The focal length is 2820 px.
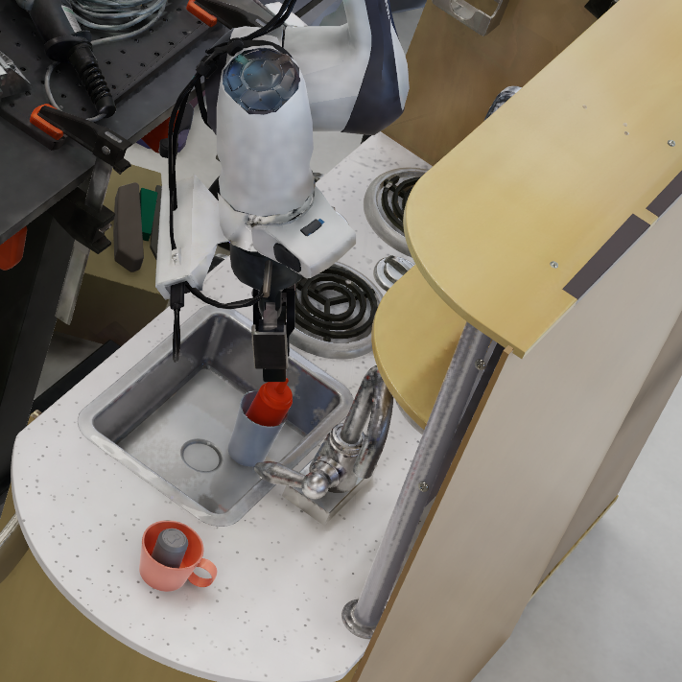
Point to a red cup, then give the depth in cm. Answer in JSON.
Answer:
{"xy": [171, 581], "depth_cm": 254.2}

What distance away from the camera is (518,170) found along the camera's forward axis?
2439 millimetres

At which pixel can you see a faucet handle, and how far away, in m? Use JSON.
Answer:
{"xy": [276, 472], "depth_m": 2.648}

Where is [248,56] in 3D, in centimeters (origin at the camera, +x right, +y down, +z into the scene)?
(-8.1, -25.0, 247.3)

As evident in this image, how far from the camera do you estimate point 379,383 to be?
2.539 m

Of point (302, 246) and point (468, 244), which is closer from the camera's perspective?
point (468, 244)

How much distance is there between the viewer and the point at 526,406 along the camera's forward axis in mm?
2502

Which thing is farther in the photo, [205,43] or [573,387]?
[205,43]

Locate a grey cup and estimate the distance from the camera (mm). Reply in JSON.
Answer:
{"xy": [257, 436], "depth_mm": 2747}

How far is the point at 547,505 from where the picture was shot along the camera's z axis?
2.994m

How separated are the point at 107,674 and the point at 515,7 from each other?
0.798 m

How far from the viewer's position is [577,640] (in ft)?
11.220

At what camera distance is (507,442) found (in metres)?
2.535

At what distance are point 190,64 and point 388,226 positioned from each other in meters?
0.281

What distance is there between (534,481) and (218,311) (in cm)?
35.9

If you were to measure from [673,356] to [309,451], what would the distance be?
2.130 ft

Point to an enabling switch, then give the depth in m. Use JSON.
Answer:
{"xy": [45, 8], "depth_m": 2.778}

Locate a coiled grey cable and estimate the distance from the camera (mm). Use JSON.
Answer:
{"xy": [103, 13], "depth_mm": 2815}

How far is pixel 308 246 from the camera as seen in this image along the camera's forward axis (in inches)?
99.31

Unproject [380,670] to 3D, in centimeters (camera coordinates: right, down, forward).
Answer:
(3.7, 31.3, 268.1)

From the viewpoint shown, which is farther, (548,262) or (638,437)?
(638,437)

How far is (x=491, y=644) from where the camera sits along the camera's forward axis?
3.285 m
